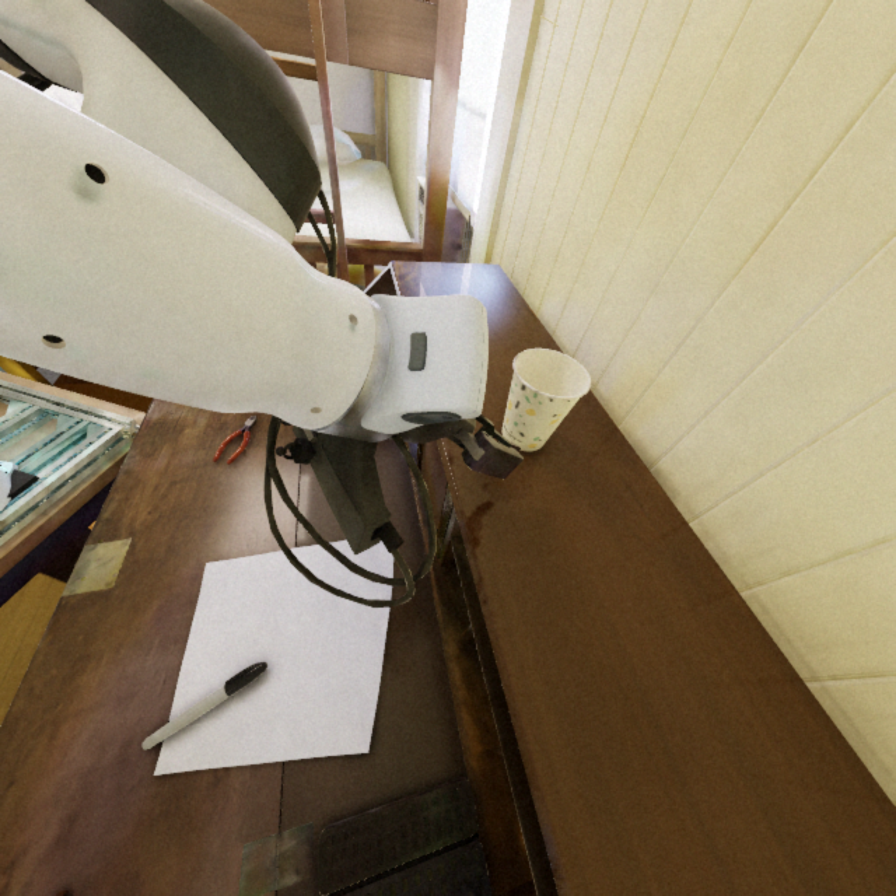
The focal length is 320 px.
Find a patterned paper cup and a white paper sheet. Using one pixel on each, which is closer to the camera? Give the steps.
Patterned paper cup: pixel (536, 405), depth ≈ 35.0 cm
White paper sheet: pixel (328, 671), depth ≈ 45.6 cm
Compare the depths: 35.0 < 45.6
Answer: patterned paper cup
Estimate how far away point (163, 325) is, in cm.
10.2
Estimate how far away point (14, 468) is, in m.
0.605
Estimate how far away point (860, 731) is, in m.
0.276
